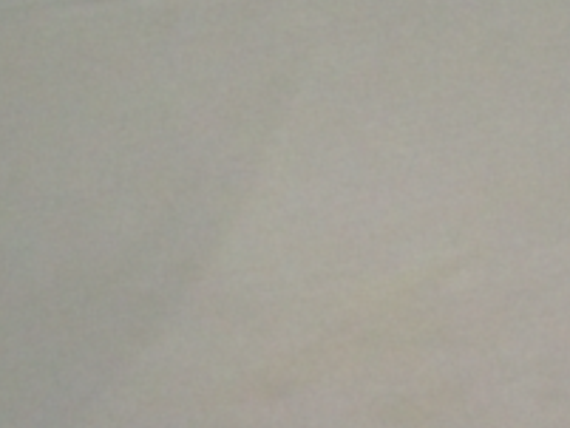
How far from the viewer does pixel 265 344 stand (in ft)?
1.13

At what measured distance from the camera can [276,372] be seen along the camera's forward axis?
0.34 meters

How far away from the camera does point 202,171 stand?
37.4 cm

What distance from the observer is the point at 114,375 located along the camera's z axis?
0.35 m

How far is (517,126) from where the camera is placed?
363mm

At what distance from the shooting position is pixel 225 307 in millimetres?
351

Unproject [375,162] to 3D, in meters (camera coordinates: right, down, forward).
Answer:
(0.017, -0.009, 0.365)

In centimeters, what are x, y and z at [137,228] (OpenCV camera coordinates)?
(-2.7, 0.3, 36.8)

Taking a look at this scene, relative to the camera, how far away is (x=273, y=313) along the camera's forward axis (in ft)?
1.14

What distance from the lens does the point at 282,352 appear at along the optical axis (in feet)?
1.12

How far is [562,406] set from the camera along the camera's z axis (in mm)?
321

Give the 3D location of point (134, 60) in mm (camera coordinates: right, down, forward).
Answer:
(-29, -30, 397)
